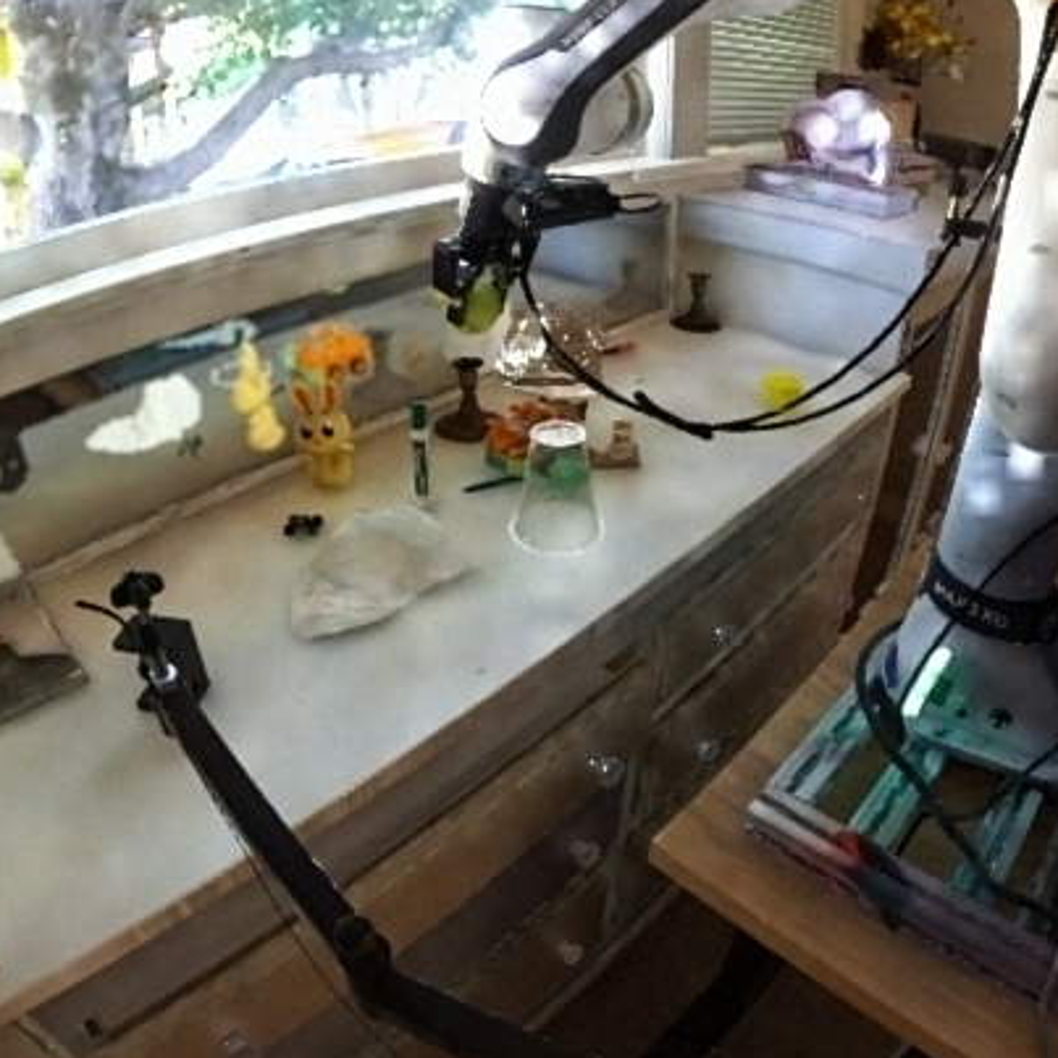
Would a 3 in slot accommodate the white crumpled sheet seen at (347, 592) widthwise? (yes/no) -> No
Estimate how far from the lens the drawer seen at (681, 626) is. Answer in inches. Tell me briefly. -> I'd estimate 34.6 in.
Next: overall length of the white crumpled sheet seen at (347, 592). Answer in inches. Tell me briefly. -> Maybe 6.2 in.
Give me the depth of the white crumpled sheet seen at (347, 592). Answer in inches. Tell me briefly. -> Approximately 29.3 in.
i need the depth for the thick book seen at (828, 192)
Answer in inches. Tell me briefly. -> The depth is 49.9 in.
